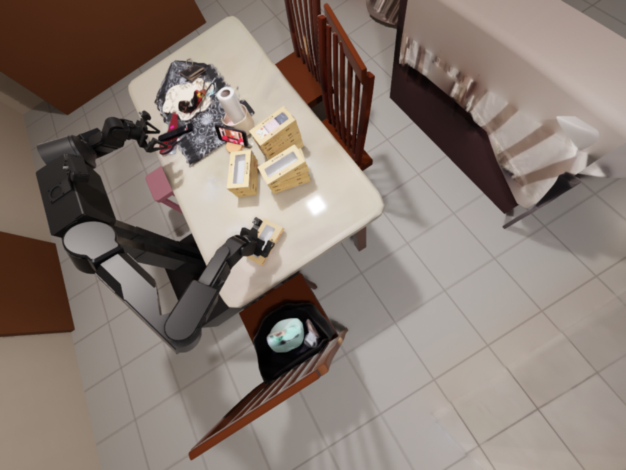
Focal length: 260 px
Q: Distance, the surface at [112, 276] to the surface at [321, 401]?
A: 1.40 metres
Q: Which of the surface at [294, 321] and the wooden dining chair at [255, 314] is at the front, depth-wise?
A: the surface at [294, 321]
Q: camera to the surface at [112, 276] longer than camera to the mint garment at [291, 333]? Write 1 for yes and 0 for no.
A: 0
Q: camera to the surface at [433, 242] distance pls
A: 1.74 metres
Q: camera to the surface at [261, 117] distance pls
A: 1.32 metres
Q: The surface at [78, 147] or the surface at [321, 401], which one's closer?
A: the surface at [78, 147]
